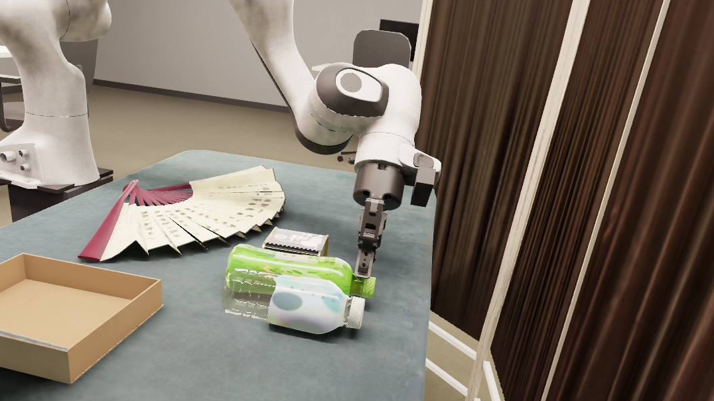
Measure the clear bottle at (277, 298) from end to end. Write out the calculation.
True span ≈ 16.3 cm
Edges: (222, 288), (349, 311)
Span in the image = √((349 - 222)² + (311 - 288)²) = 129 px
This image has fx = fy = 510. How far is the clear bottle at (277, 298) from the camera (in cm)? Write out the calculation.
Depth = focal length × true span / span in the image = 510 × 16.3 / 129 = 64.4 cm
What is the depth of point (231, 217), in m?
0.936
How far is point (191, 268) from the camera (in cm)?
78.4
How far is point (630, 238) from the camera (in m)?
0.824
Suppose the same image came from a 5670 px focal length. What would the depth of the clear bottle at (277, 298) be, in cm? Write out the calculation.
Depth = focal length × true span / span in the image = 5670 × 16.3 / 129 = 716.4 cm
